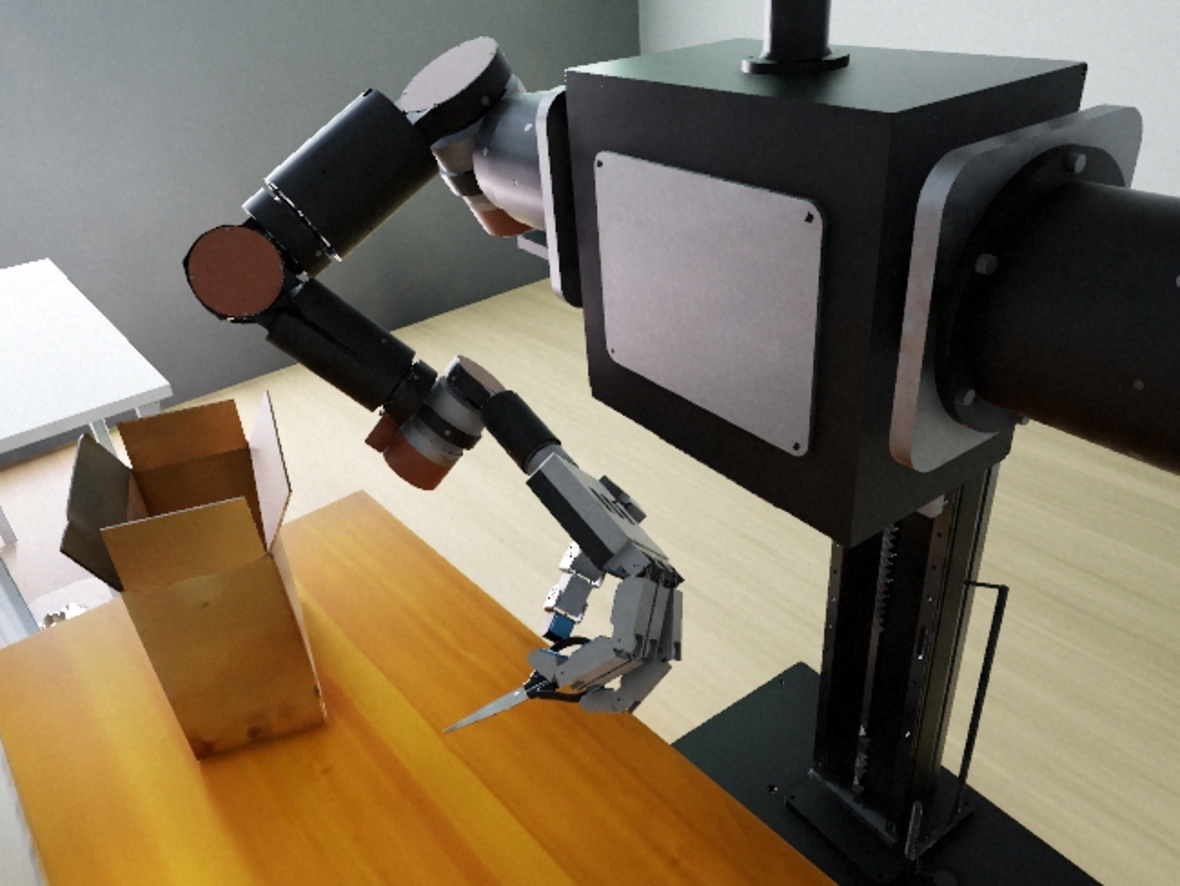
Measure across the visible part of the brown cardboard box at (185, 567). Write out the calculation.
Actual span ≈ 34.9 cm
Edge pixels: (154, 416), (225, 752)
Apparent span = √((225 - 154)² + (752 - 416)²) = 343 px
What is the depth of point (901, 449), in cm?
52.1
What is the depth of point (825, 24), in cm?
57.6
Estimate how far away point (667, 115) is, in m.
0.59
